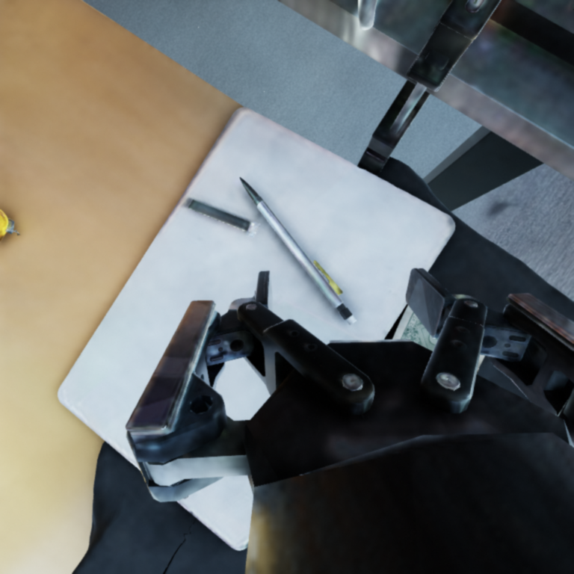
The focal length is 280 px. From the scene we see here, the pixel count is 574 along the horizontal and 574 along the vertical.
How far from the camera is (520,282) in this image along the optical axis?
0.726 ft

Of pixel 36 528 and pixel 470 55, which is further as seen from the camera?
pixel 36 528

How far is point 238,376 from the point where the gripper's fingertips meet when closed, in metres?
0.116

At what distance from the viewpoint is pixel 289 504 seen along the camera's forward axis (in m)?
0.048

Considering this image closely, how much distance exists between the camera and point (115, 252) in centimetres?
24.9

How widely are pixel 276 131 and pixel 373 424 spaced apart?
236 mm

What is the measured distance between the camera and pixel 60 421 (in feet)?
0.809

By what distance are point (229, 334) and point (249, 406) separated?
0.129m

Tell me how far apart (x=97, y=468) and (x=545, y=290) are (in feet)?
1.277

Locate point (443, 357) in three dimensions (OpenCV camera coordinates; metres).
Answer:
(0.046, 0.021, 0.083)

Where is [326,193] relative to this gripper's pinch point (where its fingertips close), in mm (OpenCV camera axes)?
(0, -69, 53)

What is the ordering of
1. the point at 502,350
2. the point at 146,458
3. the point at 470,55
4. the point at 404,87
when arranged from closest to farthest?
the point at 146,458 < the point at 502,350 < the point at 470,55 < the point at 404,87

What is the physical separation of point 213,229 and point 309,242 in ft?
0.270

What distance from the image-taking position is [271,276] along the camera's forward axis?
0.226 m

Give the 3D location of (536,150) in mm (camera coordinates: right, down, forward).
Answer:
(154, -84, 173)

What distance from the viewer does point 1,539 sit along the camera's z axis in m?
0.245

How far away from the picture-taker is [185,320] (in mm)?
104

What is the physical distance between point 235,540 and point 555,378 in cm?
23.8

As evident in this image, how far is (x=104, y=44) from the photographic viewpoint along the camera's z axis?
0.839ft

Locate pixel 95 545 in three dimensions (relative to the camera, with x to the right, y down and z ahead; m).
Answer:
(-0.138, 0.186, 0.201)

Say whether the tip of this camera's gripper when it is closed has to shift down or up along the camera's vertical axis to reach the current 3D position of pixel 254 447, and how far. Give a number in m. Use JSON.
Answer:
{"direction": "down", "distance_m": 0.045}

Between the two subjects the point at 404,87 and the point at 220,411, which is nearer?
the point at 220,411

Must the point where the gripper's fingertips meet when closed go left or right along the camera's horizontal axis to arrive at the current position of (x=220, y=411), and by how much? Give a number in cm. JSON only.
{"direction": "left", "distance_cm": 4.9}

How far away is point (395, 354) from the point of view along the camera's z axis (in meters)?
0.094

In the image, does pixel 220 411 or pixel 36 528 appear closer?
pixel 220 411

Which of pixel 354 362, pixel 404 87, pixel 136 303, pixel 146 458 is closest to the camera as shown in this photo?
pixel 146 458

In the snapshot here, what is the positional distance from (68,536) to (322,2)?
450 millimetres
